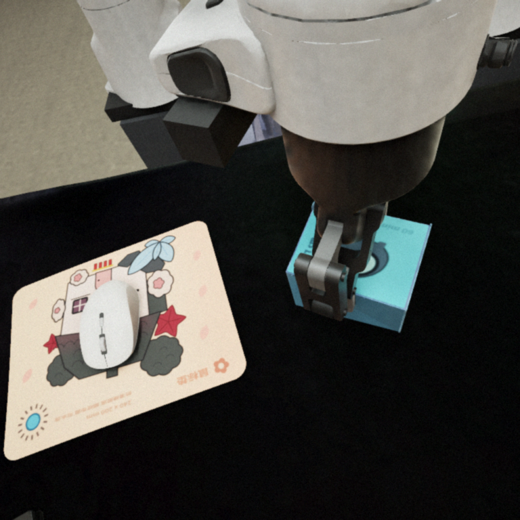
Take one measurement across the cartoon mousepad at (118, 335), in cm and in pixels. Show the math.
True size ≈ 26.0 cm
Opposite edges: (8, 376), (227, 296)
Size in pixels = √((227 − 8)² + (376 − 296)²) = 233 px
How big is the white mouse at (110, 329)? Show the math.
True size ≈ 9.6 cm
Opposite edges: (110, 281), (110, 367)
Size in pixels = 367 − 281 = 86 px
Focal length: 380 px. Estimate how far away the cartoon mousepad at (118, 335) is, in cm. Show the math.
Depth = focal length × true size / size in pixels = 380 × 26.0 / 233 = 42.4 cm
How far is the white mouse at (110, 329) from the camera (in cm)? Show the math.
Depth = focal length × true size / size in pixels = 380 × 9.6 / 86 = 42.4 cm
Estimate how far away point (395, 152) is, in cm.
15.5
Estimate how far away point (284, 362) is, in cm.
37.6
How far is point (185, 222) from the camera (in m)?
0.493
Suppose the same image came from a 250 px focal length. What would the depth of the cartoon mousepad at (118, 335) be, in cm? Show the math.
Depth = focal length × true size / size in pixels = 250 × 26.0 / 233 = 27.9 cm
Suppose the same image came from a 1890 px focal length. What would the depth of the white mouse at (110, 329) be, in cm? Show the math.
Depth = focal length × true size / size in pixels = 1890 × 9.6 / 86 = 211.0 cm
